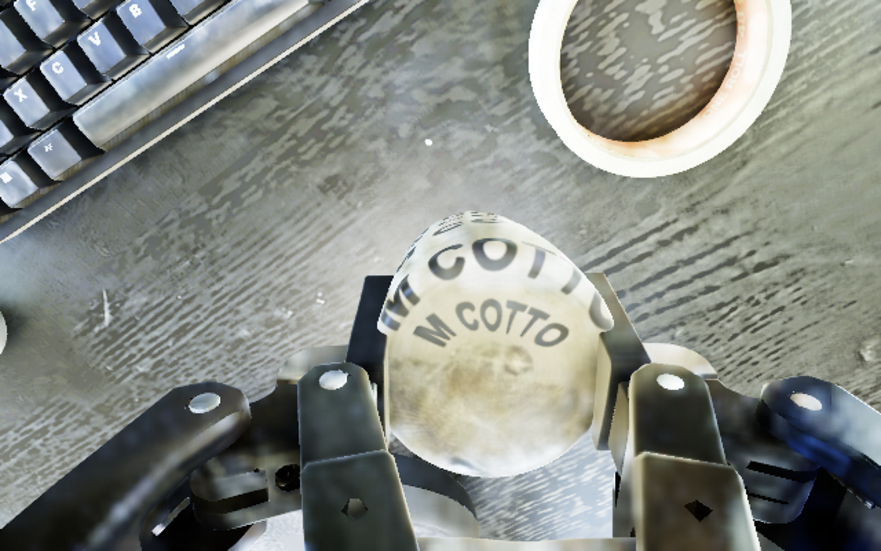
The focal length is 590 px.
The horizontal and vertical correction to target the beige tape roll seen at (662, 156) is 7.9 centimeters right and 0.9 centimeters up.
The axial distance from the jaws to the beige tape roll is 10.9 centimeters.
